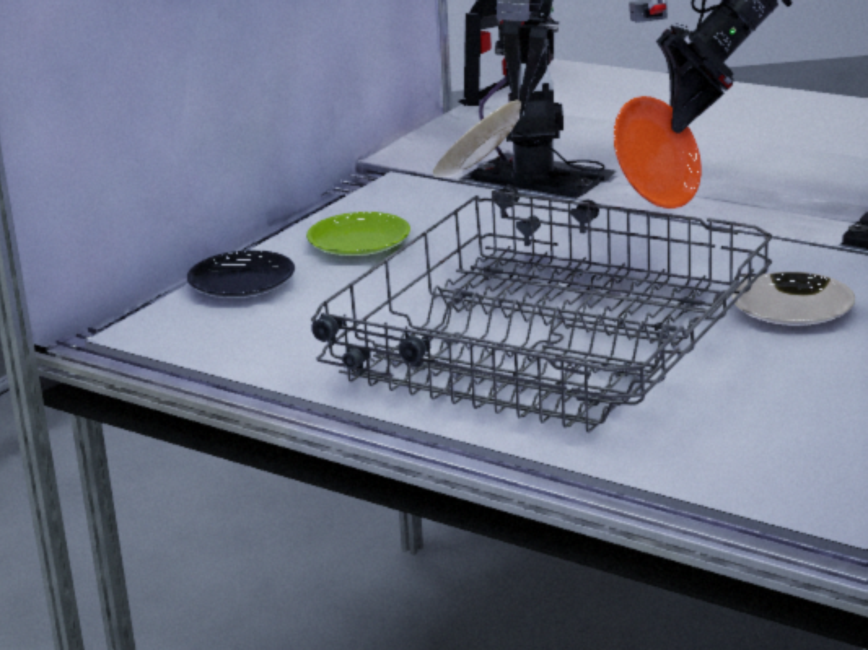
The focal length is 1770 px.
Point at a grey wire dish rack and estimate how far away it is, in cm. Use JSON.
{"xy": [414, 347], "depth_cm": 206.7}
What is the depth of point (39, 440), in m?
2.380
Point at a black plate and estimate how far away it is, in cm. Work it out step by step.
Position in the image: (214, 272)
Opposite edges: (187, 278), (294, 269)
Size in the image = √((294 - 187)² + (278 - 269)²) = 107 px
Physical size ≈ 15.0 cm
Depth = focal length · physical size / size in the image = 1770 · 15.0 / 107 = 248.1 cm
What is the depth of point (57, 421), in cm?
381.1
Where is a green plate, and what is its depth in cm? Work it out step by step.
Position in the image: (355, 237)
Opposite edges: (306, 233), (408, 233)
Size in the image = 408 - 306 = 102 px
Physical size ≈ 15.0 cm
Depth = focal length · physical size / size in the image = 1770 · 15.0 / 102 = 260.3 cm
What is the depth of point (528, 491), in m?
1.939
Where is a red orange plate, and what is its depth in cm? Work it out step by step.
Position in the image: (670, 155)
Opposite edges: (631, 99), (683, 204)
Size in the image = √((683 - 631)² + (204 - 99)²) = 117 px
Physical size ≈ 15.1 cm
Depth = focal length · physical size / size in the image = 1770 · 15.1 / 117 = 228.4 cm
